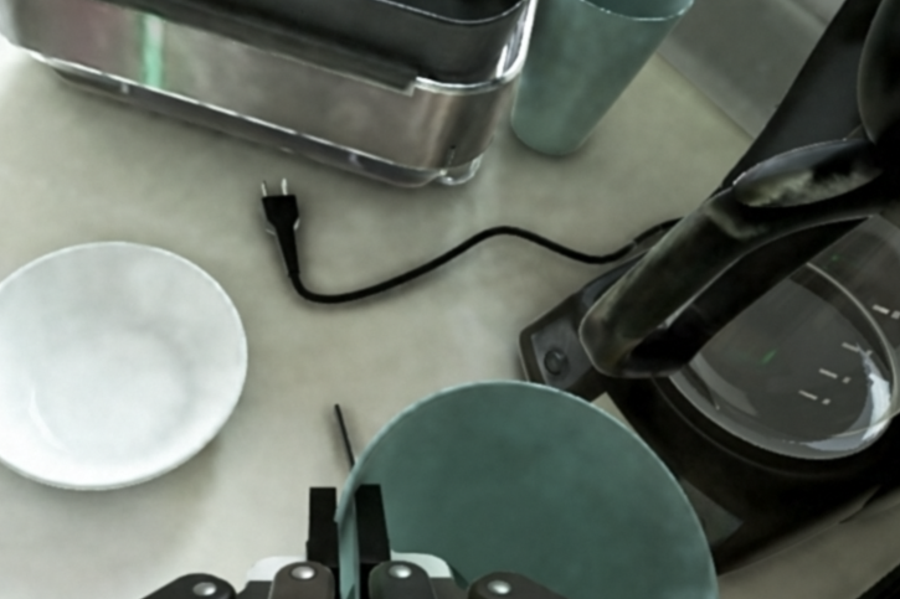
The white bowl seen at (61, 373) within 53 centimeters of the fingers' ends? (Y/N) Y
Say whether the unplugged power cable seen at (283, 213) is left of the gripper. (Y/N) Y
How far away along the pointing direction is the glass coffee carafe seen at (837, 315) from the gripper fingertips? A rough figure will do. In the gripper's forward direction, the gap from the tips to the glass coffee carafe measures 16 centimeters.
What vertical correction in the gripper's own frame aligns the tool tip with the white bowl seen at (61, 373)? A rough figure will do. The up/down move of the end effector in its own frame that lines it up with the white bowl seen at (61, 373) is 3 centimeters down.
